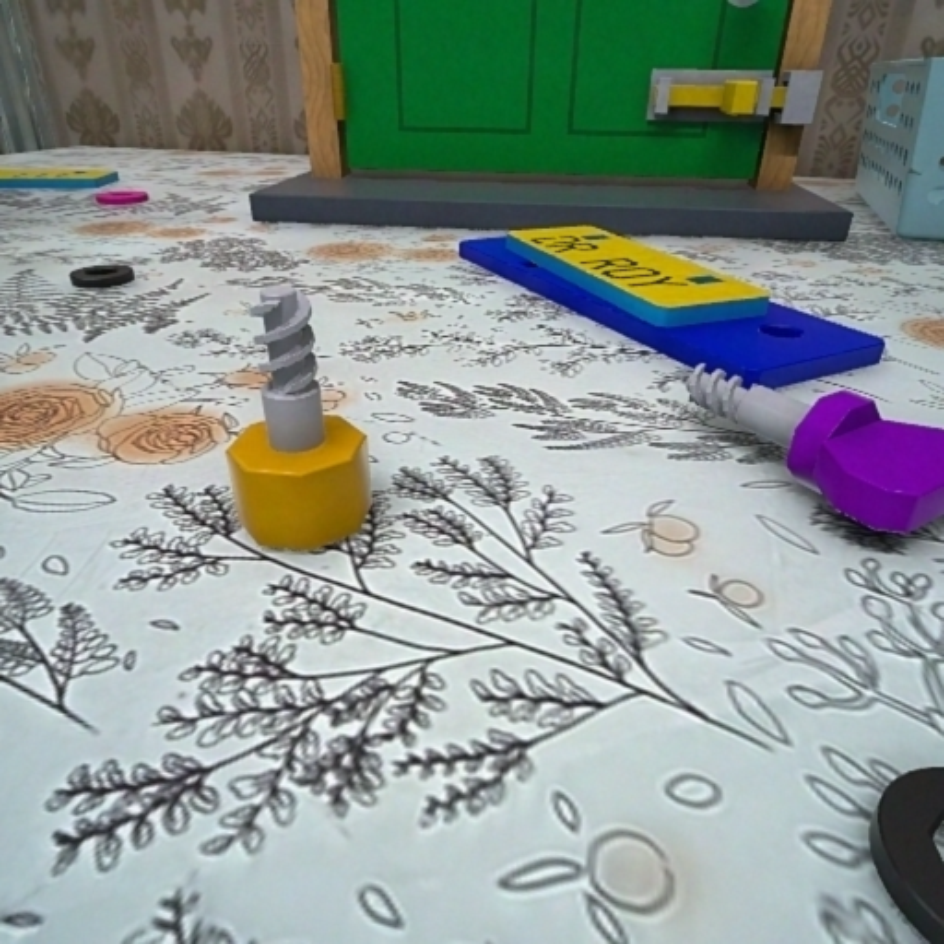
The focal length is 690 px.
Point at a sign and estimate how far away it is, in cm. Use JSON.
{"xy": [769, 354], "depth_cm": 20.0}
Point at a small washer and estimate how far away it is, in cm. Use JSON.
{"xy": [100, 275], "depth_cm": 27.9}
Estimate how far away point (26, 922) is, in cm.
7.2
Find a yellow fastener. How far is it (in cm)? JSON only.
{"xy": [314, 452], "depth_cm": 12.5}
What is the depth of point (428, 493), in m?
0.147
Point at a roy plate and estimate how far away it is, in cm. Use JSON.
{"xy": [585, 260], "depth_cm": 26.7}
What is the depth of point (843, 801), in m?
0.085
